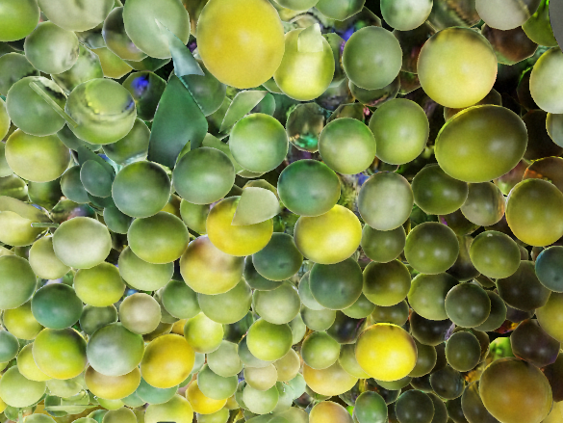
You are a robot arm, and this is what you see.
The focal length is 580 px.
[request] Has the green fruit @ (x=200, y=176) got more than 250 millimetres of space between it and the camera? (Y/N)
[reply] N
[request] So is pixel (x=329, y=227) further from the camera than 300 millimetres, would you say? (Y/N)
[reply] N
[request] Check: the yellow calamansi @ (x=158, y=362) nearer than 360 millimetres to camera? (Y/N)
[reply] Y
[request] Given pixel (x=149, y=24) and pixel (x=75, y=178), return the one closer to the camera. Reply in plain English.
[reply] Looking at pixel (x=149, y=24) and pixel (x=75, y=178), the camera sits closer to pixel (x=149, y=24).
